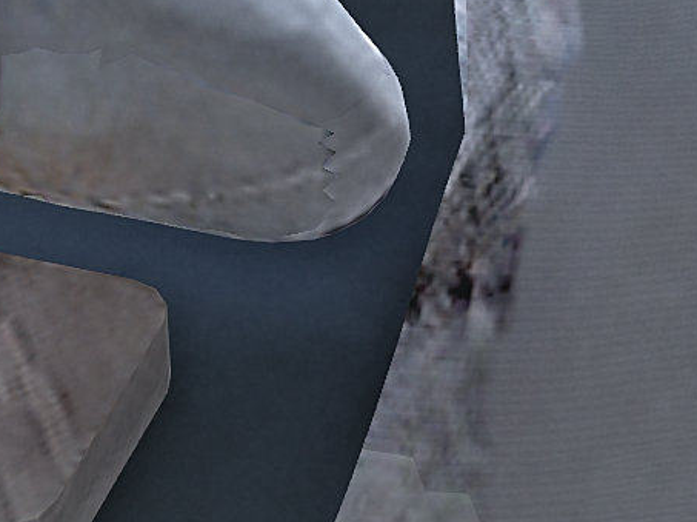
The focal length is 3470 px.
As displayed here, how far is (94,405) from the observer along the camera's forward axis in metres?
0.392

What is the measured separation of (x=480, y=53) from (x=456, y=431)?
0.056 metres

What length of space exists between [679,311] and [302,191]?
49 mm

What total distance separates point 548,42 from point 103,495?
3.19 inches

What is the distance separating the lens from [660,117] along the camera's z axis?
1.348 ft

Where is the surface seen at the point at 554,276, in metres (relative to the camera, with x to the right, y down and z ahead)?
(0.024, 0.002, 0.402)

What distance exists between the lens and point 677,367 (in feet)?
1.254

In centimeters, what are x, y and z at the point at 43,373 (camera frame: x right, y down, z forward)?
(-3.5, 1.3, 39.7)

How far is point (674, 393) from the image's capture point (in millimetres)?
380

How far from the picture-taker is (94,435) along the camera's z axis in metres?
0.388

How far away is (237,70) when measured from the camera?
0.401 metres

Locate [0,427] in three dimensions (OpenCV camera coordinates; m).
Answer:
(-0.039, 0.019, 0.389)

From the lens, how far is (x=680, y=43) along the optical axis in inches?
16.41

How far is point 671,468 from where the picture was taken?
374mm

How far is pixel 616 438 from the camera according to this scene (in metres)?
0.381
